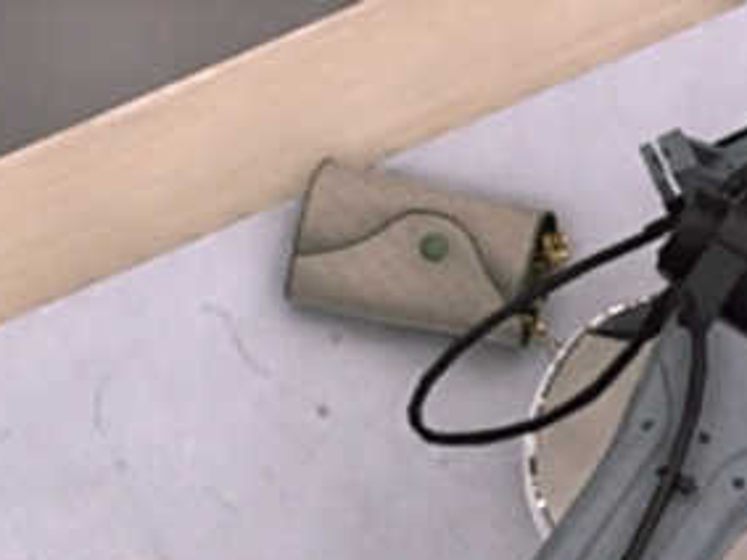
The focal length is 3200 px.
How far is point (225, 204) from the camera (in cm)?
144.7
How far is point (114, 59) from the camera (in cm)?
209.4
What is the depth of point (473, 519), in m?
1.409
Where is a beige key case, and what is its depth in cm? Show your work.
Pixel: (352, 252)
Edge pixels: (412, 324), (443, 190)
Span in pixels = sqrt((443 - 412)^2 + (324 - 190)^2) = 138 px
Real span: about 6.1 cm
Distance from the camera = focal length * real span / span in pixels = 3200 * 6.1 / 138 = 141.4 cm
